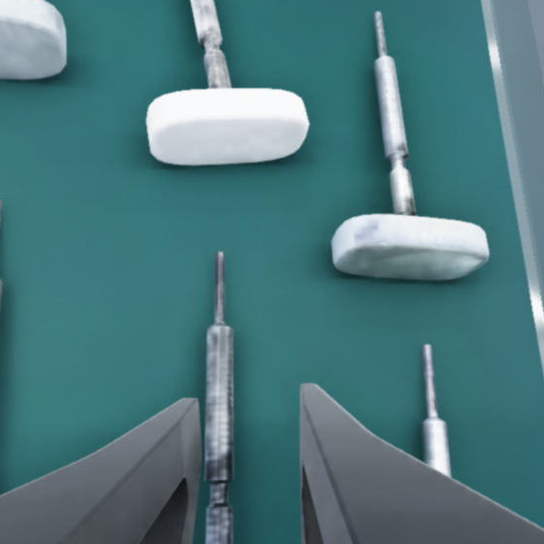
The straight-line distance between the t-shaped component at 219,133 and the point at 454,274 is 67 mm.
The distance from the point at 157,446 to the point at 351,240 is 69 mm.
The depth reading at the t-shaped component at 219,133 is 128 mm.
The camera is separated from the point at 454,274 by 142 mm.
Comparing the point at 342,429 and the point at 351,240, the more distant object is the point at 351,240.
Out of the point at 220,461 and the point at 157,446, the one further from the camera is the point at 220,461.
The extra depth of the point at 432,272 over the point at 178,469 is 55 mm.
